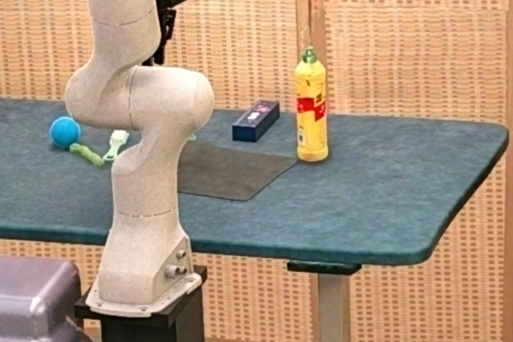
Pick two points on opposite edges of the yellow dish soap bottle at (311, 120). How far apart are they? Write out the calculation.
Real size ≈ 20.4 cm
Endpoints: (309, 63), (313, 161)
Size in the image = sqrt((313 - 309)^2 + (161 - 63)^2) = 98 px
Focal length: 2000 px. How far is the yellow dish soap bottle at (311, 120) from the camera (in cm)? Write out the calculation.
Distance = focal length * real size / size in the image = 2000 * 20.4 / 98 = 416.3 cm
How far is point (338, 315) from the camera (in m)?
4.056
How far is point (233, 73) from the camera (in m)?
4.579
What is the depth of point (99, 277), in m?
3.388
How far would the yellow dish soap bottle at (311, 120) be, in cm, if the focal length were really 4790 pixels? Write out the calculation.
Distance = focal length * real size / size in the image = 4790 * 20.4 / 98 = 997.1 cm
